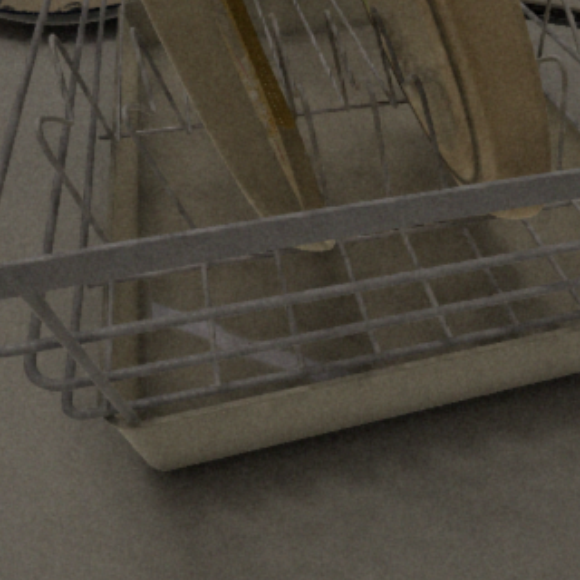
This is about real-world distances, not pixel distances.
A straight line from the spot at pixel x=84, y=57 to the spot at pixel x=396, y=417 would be 419 millimeters long.
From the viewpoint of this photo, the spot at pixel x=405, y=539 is 232 millimeters away.
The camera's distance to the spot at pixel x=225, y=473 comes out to 255 millimeters.
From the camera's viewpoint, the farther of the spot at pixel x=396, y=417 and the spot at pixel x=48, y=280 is the spot at pixel x=396, y=417.
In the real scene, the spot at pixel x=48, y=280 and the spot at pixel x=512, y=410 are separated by 212 millimeters, point to point.
